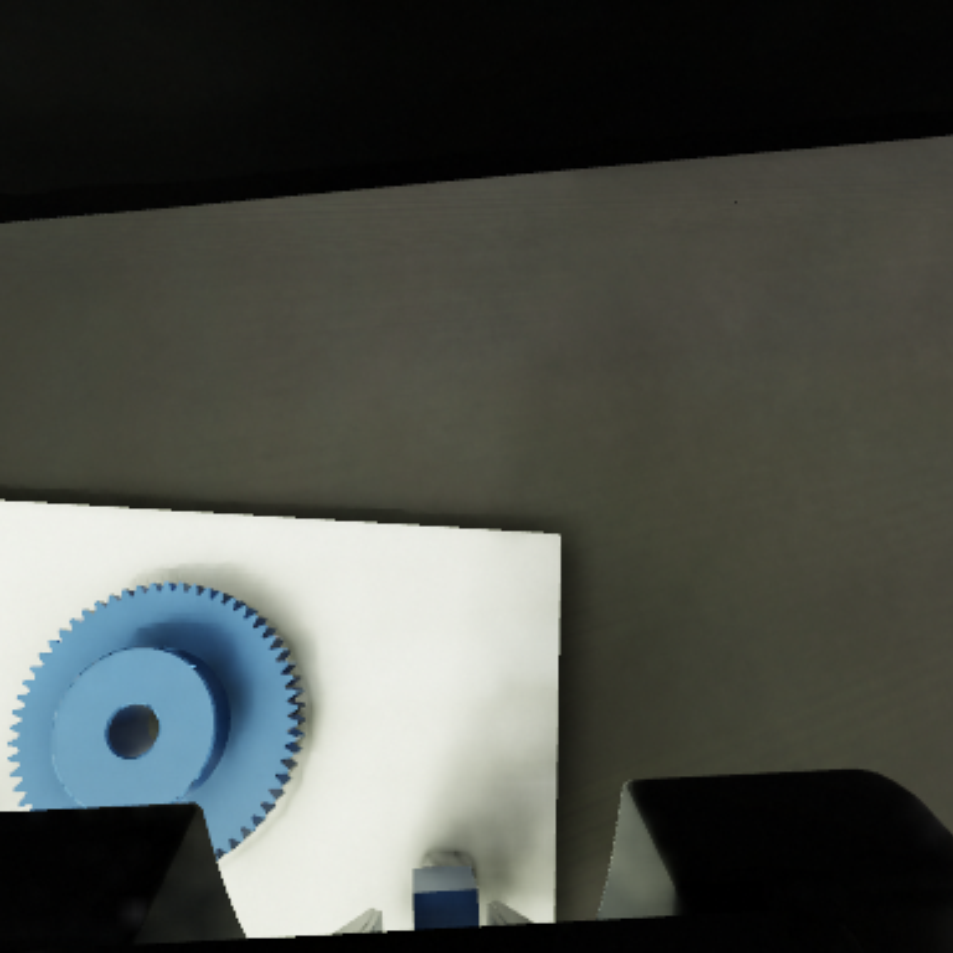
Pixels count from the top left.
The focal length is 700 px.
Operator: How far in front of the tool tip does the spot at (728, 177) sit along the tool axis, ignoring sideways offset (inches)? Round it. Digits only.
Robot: 5
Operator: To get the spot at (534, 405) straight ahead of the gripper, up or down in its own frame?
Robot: up
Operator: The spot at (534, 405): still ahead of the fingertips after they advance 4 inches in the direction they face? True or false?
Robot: false
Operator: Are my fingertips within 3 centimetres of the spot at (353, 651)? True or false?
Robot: false
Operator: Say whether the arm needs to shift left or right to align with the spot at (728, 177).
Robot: right
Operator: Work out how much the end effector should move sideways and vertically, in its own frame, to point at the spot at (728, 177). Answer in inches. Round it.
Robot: right by 4; up by 6
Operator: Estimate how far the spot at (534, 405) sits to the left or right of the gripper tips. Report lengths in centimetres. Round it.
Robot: right by 3
